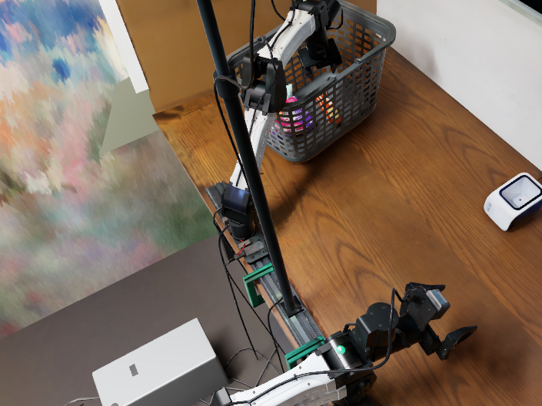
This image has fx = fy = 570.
* **the grey plastic basket @ (357, 95) distance to camera:** 1.8 meters.
* **pixel (405, 143) distance to camera:** 1.6 meters.
* **the white barcode scanner @ (515, 204) distance to camera:** 1.4 meters.
* **the black cable @ (214, 88) distance to camera:** 0.8 meters.
* **pixel (383, 324) distance to camera:** 1.0 meters.
